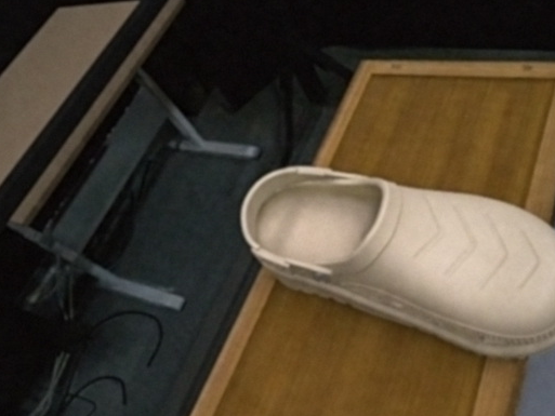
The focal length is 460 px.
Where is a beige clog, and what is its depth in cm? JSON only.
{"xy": [506, 260], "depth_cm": 28.8}
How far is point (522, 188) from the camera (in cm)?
38.2
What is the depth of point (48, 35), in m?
1.554
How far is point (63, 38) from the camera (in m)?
1.502
